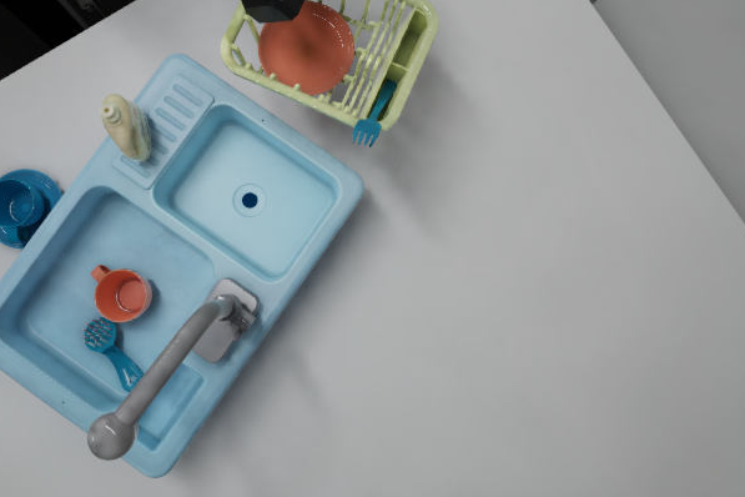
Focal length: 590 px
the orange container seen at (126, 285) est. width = 0.06 metres
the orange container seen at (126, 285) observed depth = 0.69 metres
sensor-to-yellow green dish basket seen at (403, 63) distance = 0.61 metres
